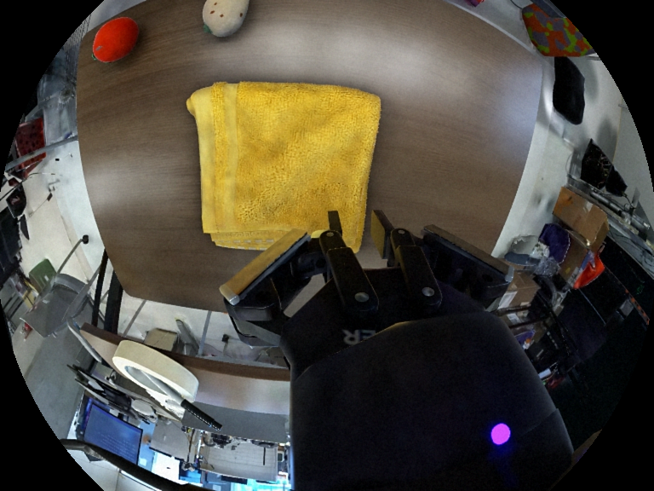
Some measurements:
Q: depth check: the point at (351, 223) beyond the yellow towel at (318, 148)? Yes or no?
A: Yes
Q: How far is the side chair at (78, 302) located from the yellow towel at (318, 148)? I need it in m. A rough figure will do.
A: Approx. 1.28m
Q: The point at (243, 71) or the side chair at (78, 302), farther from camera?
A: The side chair at (78, 302)
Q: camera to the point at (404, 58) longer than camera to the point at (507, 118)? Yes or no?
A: No
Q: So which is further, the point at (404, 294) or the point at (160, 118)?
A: The point at (160, 118)
